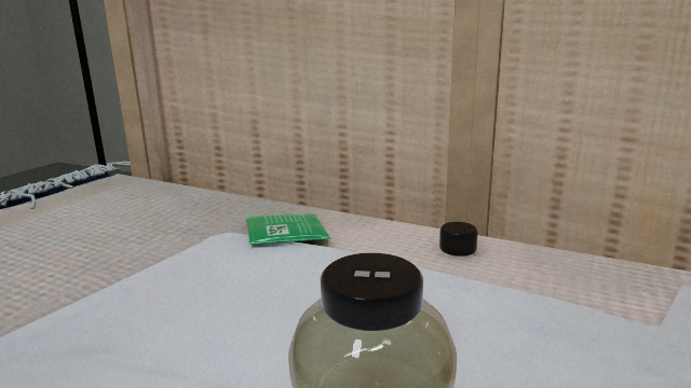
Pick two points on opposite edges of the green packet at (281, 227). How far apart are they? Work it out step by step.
Real size ≈ 7.7 cm
Opposite edges: (248, 230), (322, 225)
Apparent size = sqrt((322 - 248)^2 + (230 - 225)^2) = 74 px
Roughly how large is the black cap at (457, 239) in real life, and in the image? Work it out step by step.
Real size ≈ 3.5 cm
Opposite edges: (439, 239), (476, 239)
Apparent size = 476 - 439 = 37 px
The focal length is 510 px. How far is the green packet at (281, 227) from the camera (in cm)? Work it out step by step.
Depth = focal length * real size / apparent size = 510 * 7.7 / 74 = 53.1 cm
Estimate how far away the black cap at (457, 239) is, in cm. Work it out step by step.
Depth = focal length * real size / apparent size = 510 * 3.5 / 37 = 48.2 cm
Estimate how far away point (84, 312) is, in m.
0.390
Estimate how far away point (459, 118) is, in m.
0.659
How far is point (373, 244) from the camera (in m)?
0.513
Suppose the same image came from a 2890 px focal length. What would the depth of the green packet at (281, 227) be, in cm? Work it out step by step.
Depth = focal length * real size / apparent size = 2890 * 7.7 / 74 = 300.7 cm
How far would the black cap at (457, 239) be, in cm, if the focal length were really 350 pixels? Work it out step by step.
Depth = focal length * real size / apparent size = 350 * 3.5 / 37 = 33.1 cm
